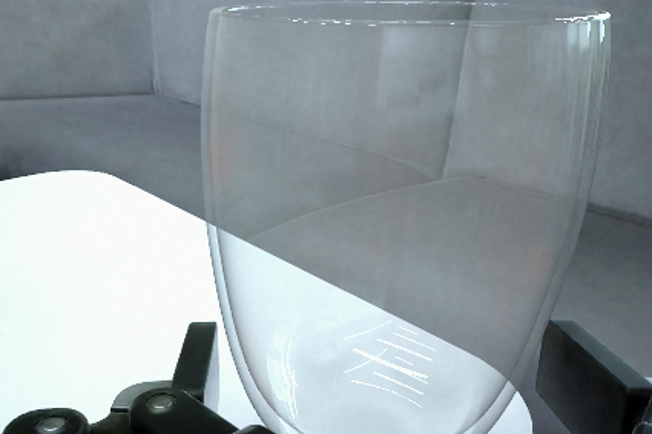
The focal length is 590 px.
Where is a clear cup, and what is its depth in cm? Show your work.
Position in the image: (373, 324)
Edges: (209, 241), (576, 241)
Size in the image = 576 - 209 = 367 px
True size ≈ 7.4 cm
Depth = focal length · true size / size in the image = 590 · 7.4 / 367 = 11.9 cm
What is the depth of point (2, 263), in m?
0.281
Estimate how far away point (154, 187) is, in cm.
102.5
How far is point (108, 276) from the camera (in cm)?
26.7
